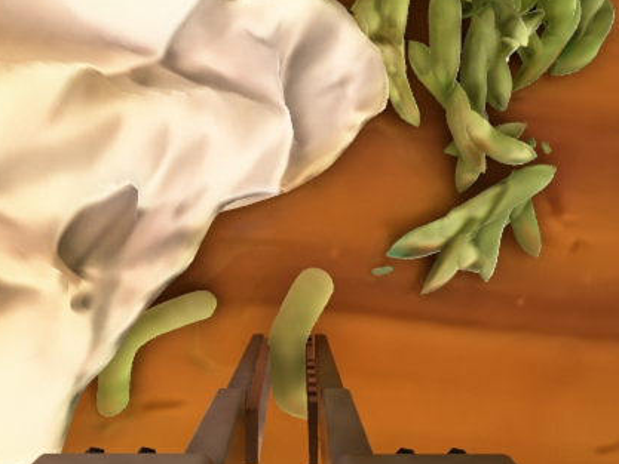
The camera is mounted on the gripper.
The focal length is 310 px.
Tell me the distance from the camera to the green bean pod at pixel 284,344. That's 11 centimeters.
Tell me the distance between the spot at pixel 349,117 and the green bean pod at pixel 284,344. Best guess: 9 centimeters.
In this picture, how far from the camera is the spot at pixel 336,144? The spot at pixel 336,144 sits about 13 centimeters away.
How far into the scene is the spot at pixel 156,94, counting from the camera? Its depth is about 8 centimeters.
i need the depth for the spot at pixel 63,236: 10 centimeters, roughly.
